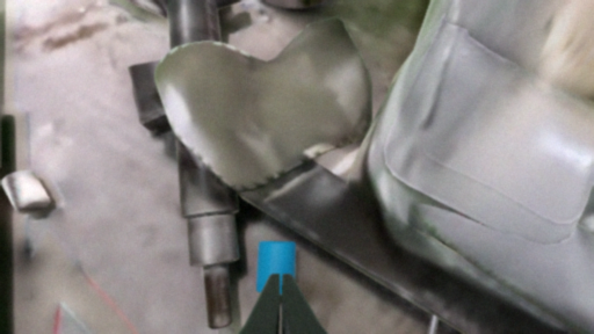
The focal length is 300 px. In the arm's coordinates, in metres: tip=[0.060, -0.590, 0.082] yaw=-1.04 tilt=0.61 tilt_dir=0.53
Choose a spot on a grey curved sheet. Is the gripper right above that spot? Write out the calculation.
Grey curved sheet: pixel (304, 102)
Going straight down, the gripper lands at: (279, 280)
Error right in the picture ~ 0.010 m
Error up in the picture ~ 0.079 m
Picture right, in the arm's axes = (cos(yaw), sin(yaw)) = (cos(-1.04), sin(-1.04)) = (0.506, -0.862)
Picture up, in the arm's axes = (-sin(yaw), cos(yaw)) = (0.862, 0.506)
Move = error right * picture right + error up * picture up = 0.010 * (0.506, -0.862) + 0.079 * (0.862, 0.506) = (0.073, 0.031) m
New position = tip + move = (0.060, -0.590) + (0.073, 0.031) = (0.133, -0.559) m
Distance to move = sqrt(0.073**2 + 0.031**2) = 0.079 m
Lined up (within 0.02 m)? 0.079 >= 0.02, so no
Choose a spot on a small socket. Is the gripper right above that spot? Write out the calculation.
Small socket: pixel (16, 186)
Going straight down, the gripper lands at: (279, 280)
Error right in the picture ~ -0.112 m
Error up in the picture ~ 0.038 m
Picture right, in the arm's axes = (cos(yaw), sin(yaw)) = (cos(-1.04), sin(-1.04)) = (0.506, -0.862)
Picture up, in the arm's axes = (-sin(yaw), cos(yaw)) = (0.862, 0.506)
Move = error right * picture right + error up * picture up = -0.112 * (0.506, -0.862) + 0.038 * (0.862, 0.506) = (-0.024, 0.116) m
New position = tip + move = (0.060, -0.590) + (-0.024, 0.116) = (0.036, -0.474) m
Distance to move = sqrt((-0.024)**2 + 0.116**2) = 0.118 m
Lined up (within 0.02 m)? 0.118 >= 0.02, so no
